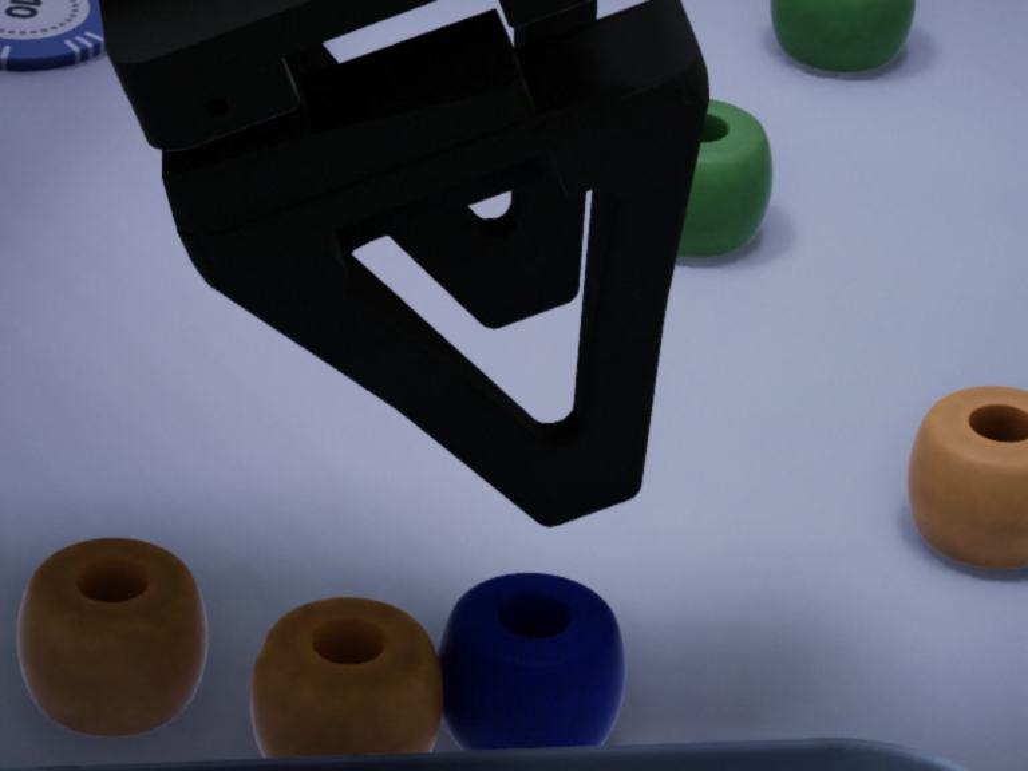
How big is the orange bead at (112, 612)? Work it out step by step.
Actual size ~ 3.0 cm
Endpoints: (112, 538), (112, 737)
Size in pixels = 737 - 538 = 199 px
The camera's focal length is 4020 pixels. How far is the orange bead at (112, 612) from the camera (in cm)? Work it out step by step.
Distance = focal length * actual size / size in pixels = 4020 * 3.0 / 199 = 60.6 cm
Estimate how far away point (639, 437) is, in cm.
53.8
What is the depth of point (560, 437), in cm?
53.7
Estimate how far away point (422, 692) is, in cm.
58.3
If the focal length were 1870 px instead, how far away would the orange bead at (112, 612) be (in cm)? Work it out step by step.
Distance = focal length * actual size / size in pixels = 1870 * 3.0 / 199 = 28.2 cm
